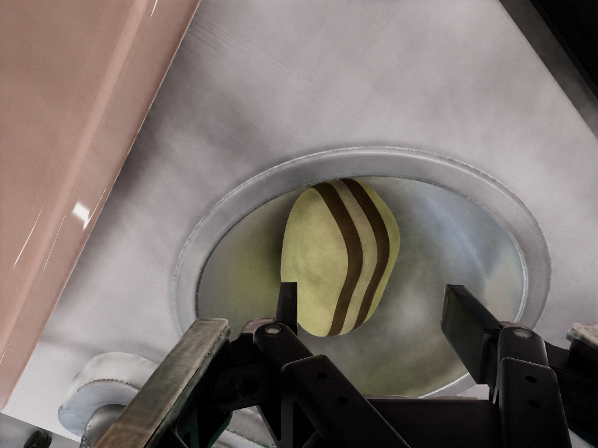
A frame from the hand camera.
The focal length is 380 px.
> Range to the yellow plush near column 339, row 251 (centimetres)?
15.9 centimetres
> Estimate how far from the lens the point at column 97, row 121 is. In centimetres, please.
8.6 centimetres
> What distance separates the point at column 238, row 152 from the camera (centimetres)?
13.1 centimetres
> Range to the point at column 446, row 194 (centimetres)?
17.9 centimetres
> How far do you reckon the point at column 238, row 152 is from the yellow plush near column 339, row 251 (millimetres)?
59 millimetres
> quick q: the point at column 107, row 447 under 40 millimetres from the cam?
No
